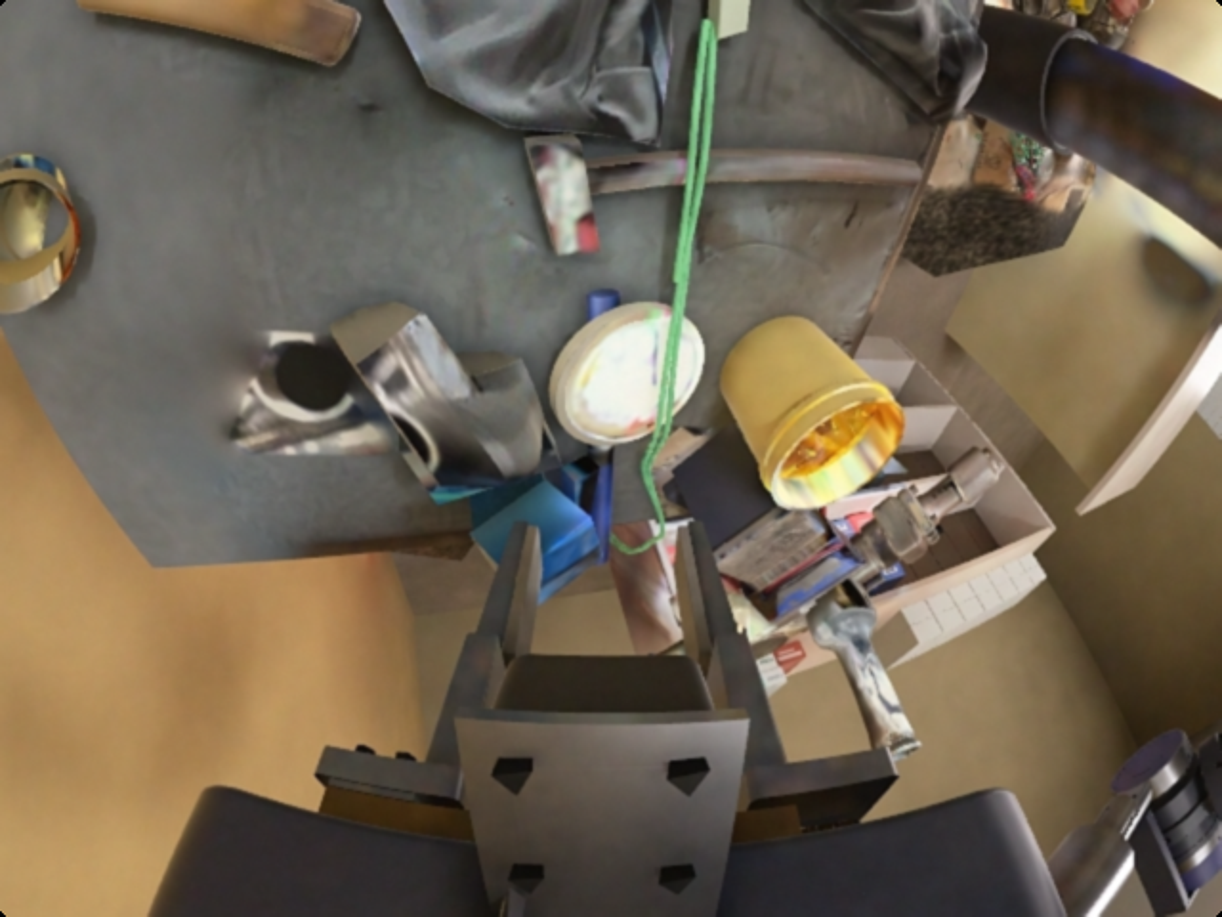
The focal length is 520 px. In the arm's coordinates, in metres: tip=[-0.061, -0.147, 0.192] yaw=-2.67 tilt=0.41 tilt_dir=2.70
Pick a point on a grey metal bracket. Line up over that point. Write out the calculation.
Grey metal bracket: pixel (438, 421)
Going straight down, the gripper lands at: (522, 262)
Gap right in the image ≈ -0.062 m
Gap up in the image ≈ -0.062 m
Image right, in the arm's axes = (cos(yaw), sin(yaw)) = (cos(-2.67), sin(-2.67)) = (-0.891, -0.454)
Image up, in the arm's axes = (-sin(yaw), cos(yaw)) = (0.454, -0.891)
Move = gap right × image right + gap up × image up = -0.062 × (-0.891, -0.454) + (-0.062) × (0.454, -0.891) = (0.027, 0.083) m
Goal = tip + move = (-0.061, -0.147) + (0.027, 0.083) = (-0.034, -0.064) m
Length of the move = √(0.027² + 0.083²) = 0.087 m
Lined up to begin with (within 0.02 m)? 0.087 ≥ 0.02, so no
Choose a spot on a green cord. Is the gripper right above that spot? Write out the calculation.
Green cord: pixel (728, 12)
Going straight down, the gripper lands at: (522, 262)
Gap right in the image ≈ 0.105 m
Gap up in the image ≈ 0.140 m
Image right, in the arm's axes = (cos(yaw), sin(yaw)) = (cos(-2.67), sin(-2.67)) = (-0.891, -0.454)
Image up, in the arm's axes = (-sin(yaw), cos(yaw)) = (0.454, -0.891)
Move = gap right × image right + gap up × image up = 0.105 × (-0.891, -0.454) + 0.140 × (0.454, -0.891) = (-0.030, -0.172) m
Goal = tip + move = (-0.061, -0.147) + (-0.030, -0.172) = (-0.091, -0.319) m
Length of the move = √((-0.030)² + (-0.172)²) = 0.175 m
Lined up (within 0.02 m)? 0.175 ≥ 0.02, so no
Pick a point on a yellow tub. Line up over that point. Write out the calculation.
Yellow tub: pixel (808, 388)
Going straight down, the gripper lands at: (522, 262)
Gap right in the image ≈ 0.158 m
Gap up in the image ≈ -0.066 m
Image right, in the arm's axes = (cos(yaw), sin(yaw)) = (cos(-2.67), sin(-2.67)) = (-0.891, -0.454)
Image up, in the arm's axes = (-sin(yaw), cos(yaw)) = (0.454, -0.891)
Move = gap right × image right + gap up × image up = 0.158 × (-0.891, -0.454) + (-0.066) × (0.454, -0.891) = (-0.171, -0.013) m
Goal = tip + move = (-0.061, -0.147) + (-0.171, -0.013) = (-0.232, -0.160) m
Length of the move = √((-0.171)² + (-0.013)²) = 0.171 m
Lined up to begin with (within 0.02 m)? 0.171 ≥ 0.02, so no
